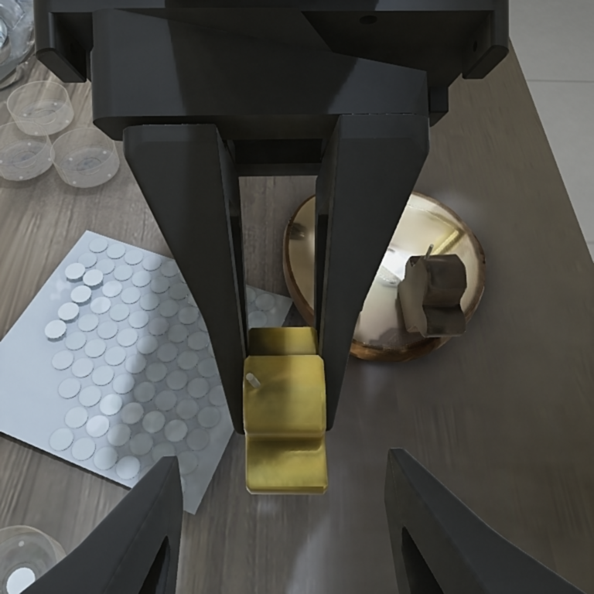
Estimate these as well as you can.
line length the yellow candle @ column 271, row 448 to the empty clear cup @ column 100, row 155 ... 0.267 m
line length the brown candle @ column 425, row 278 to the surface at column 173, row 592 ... 0.160 m
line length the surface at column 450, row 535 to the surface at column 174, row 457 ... 0.054 m
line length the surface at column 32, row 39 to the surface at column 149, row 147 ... 0.351 m
